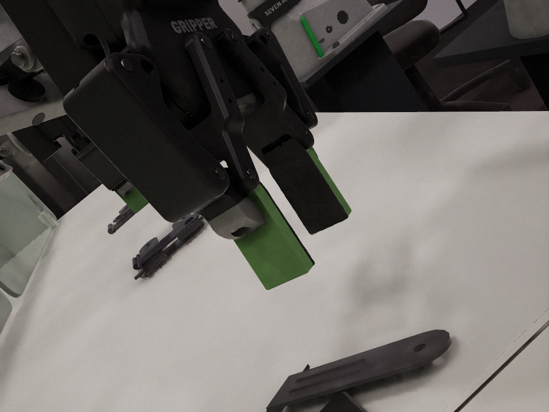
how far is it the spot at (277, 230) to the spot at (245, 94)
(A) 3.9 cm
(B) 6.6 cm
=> B
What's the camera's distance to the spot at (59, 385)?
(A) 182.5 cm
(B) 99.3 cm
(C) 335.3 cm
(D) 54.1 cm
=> D
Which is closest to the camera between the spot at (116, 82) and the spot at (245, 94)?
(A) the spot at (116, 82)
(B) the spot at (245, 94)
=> A
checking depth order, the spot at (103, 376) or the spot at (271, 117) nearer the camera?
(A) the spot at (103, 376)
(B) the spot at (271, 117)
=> B
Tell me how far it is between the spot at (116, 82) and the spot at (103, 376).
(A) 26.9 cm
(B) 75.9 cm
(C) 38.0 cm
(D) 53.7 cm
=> C
